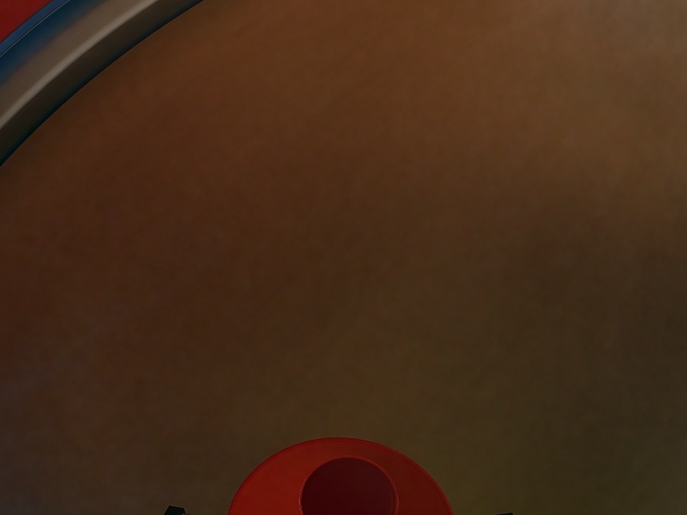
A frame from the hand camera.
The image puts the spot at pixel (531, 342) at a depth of 21.4 centimetres.
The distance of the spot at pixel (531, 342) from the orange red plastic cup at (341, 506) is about 13.6 centimetres.
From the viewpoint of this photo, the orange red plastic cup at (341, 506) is 18.5 centimetres away.
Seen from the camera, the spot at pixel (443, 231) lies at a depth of 24.2 centimetres.
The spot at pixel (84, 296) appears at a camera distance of 23.7 centimetres.
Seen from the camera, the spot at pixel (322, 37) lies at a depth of 31.4 centimetres.
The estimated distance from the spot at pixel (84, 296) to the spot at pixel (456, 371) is 23.4 centimetres.
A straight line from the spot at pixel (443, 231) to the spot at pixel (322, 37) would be 19.8 centimetres long.
